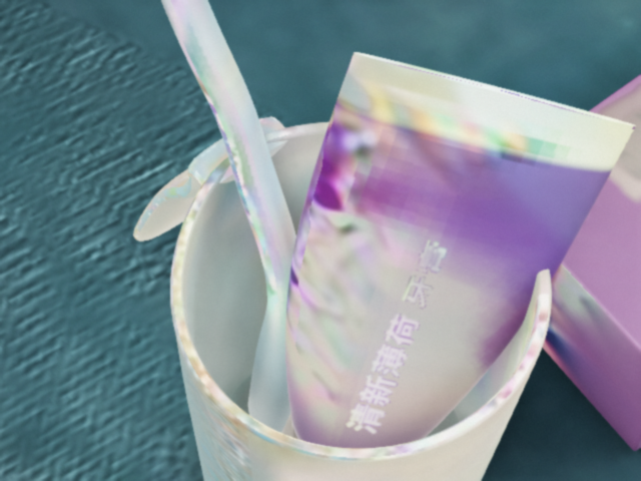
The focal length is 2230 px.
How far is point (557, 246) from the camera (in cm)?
47.9
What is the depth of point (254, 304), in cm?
54.5
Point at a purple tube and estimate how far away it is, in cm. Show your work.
Position in the image: (397, 220)
Opposite edges: (297, 233), (530, 300)
Span in the image = √((530 - 297)² + (300 - 233)²) = 242 px
True span ≈ 5.3 cm
Distance = focal length × true span / span in the image = 2230 × 5.3 / 242 = 48.8 cm
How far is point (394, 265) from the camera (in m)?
0.479
